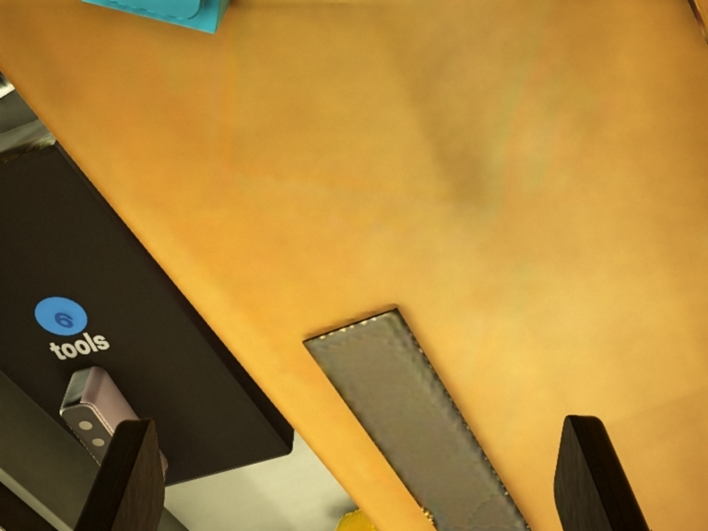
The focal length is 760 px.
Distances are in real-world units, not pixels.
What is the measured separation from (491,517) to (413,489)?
2.9 centimetres

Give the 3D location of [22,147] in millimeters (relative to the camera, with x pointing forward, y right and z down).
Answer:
(307, -133, -47)

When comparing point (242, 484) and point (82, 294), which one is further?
point (242, 484)

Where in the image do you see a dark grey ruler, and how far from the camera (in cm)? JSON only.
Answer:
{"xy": [453, 457], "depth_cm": 22.7}

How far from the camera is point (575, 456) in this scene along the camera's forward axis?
0.14 meters

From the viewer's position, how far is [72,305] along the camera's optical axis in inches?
13.66

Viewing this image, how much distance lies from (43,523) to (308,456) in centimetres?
14.8

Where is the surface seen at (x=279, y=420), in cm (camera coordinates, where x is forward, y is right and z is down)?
(41.4, -4.0, 8.4)

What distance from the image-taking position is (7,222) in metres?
0.32

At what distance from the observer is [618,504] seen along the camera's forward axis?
12.1cm

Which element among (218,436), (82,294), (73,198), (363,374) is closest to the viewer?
(363,374)

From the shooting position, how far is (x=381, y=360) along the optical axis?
0.21m

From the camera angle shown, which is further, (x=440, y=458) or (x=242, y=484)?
(x=242, y=484)

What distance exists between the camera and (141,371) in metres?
0.37

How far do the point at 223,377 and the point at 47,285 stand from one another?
9.4 cm

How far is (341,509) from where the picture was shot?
0.48 meters

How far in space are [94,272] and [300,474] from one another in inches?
7.72

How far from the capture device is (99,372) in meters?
0.37
